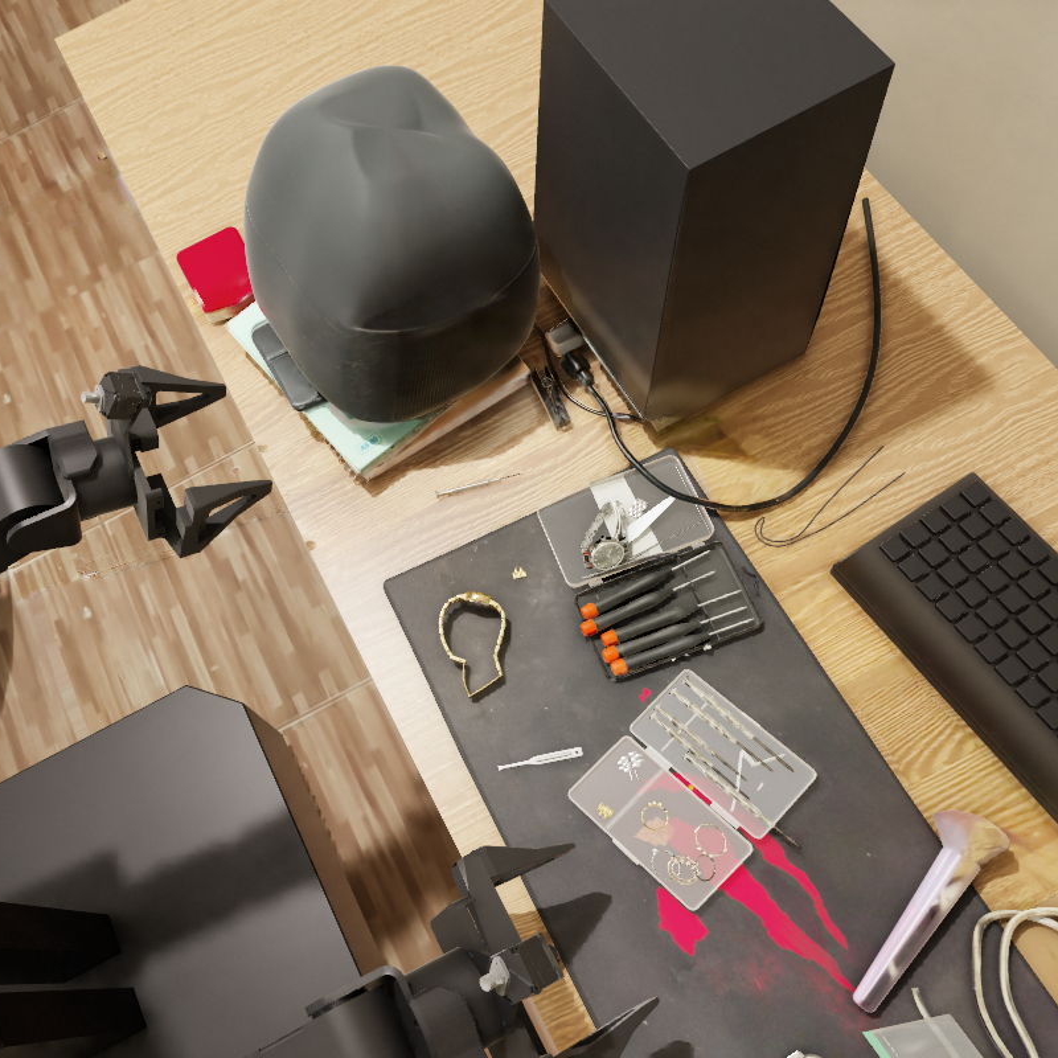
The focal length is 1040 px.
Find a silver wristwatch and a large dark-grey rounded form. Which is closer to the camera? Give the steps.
Silver wristwatch: pixel (607, 558), depth ≈ 81.6 cm
Large dark-grey rounded form: pixel (382, 208), depth ≈ 71.2 cm
Compare the depths: 71.2 < 81.6
Closer to the camera: large dark-grey rounded form
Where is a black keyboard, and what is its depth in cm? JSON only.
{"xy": [1013, 616], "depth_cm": 75.1}
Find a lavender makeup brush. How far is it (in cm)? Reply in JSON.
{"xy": [906, 940], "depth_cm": 67.7}
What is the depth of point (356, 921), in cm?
139.6
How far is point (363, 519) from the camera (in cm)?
88.5
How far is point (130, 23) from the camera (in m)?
1.173
